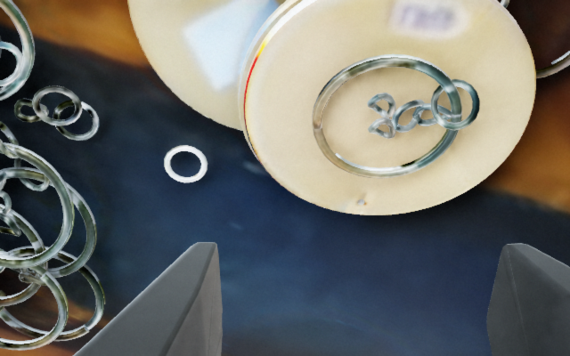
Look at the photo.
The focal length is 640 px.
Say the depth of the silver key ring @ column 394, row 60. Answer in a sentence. Relative to the camera, the silver key ring @ column 394, row 60 sits at a depth of 0.104 m.
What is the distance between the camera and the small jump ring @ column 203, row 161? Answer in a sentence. Seen from the camera, the small jump ring @ column 203, row 161 lies at a depth of 0.126 m.
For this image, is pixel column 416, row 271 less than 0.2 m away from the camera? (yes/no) yes
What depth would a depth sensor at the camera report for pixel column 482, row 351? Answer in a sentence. In this image, the depth of pixel column 482, row 351 is roughly 0.159 m.
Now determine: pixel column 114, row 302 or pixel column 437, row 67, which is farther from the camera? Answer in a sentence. Looking at pixel column 114, row 302 and pixel column 437, row 67, the one further back is pixel column 114, row 302.
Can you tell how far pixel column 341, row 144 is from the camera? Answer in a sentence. The z-distance from the camera to pixel column 341, row 144 is 0.118 m.
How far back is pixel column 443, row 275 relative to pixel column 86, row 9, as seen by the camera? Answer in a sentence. The range offset of pixel column 443, row 275 beyond pixel column 86, row 9 is 0.034 m.
